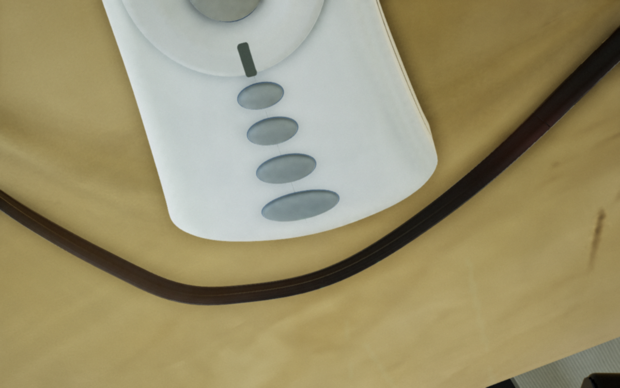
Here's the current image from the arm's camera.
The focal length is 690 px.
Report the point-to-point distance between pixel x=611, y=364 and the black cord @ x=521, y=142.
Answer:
Close to 1.420 meters.
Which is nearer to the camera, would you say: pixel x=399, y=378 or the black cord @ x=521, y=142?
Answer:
Closer: the black cord @ x=521, y=142
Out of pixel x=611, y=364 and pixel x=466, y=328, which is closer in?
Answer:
The nearer one is pixel x=466, y=328.
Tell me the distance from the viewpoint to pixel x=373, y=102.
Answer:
Somewhere near 0.131 meters.
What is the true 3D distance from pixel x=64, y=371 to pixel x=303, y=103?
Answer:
Approximately 0.145 meters.
